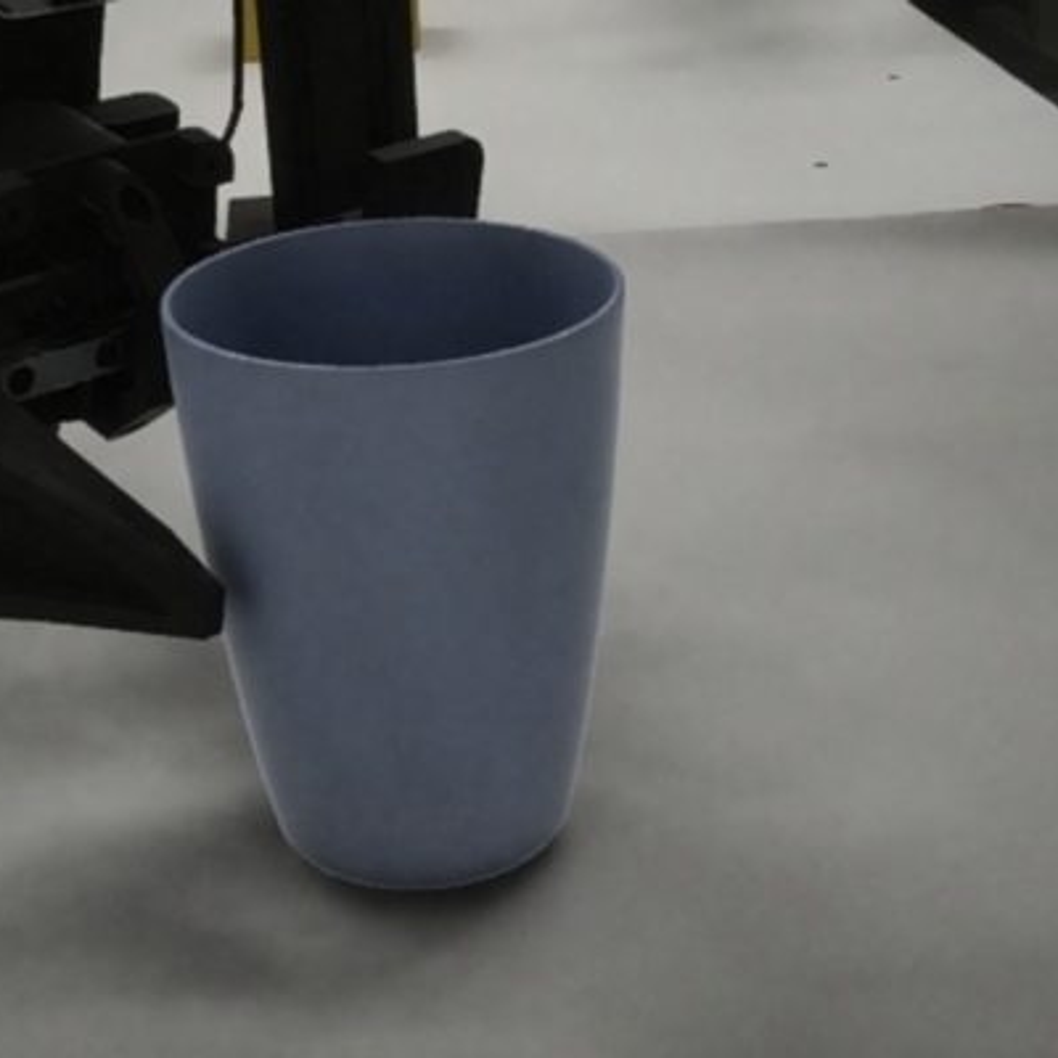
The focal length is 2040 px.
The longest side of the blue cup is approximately 12.1 cm.
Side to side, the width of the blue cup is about 6.8 cm.
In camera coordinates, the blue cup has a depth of 31.3 cm.
